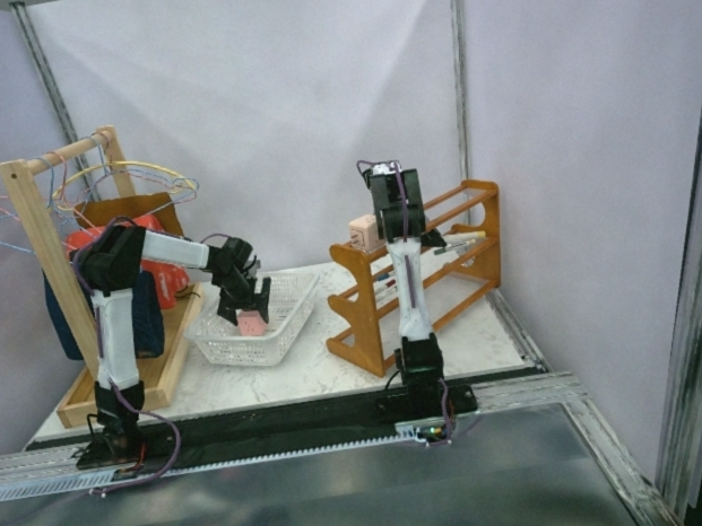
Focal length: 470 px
Could you estimate how far the white plastic basket at (x=271, y=351) is from the camera? Roughly is fine.
113 centimeters
is pixel (x=172, y=359) nearer to camera compared to pixel (x=299, y=506)
Write 1 for yes and 0 for no.
0
Distance, pixel (x=299, y=506) to the wooden clothes rack at (x=36, y=212)? Roughly is fine.
72 centimeters
Check whether pixel (x=379, y=281) lies at a greater depth than pixel (x=434, y=340). Write 1 for yes and 0 for no.
1
how far between the white plastic basket at (x=271, y=351) and pixel (x=172, y=359)
Roughly is fine.
25 centimeters
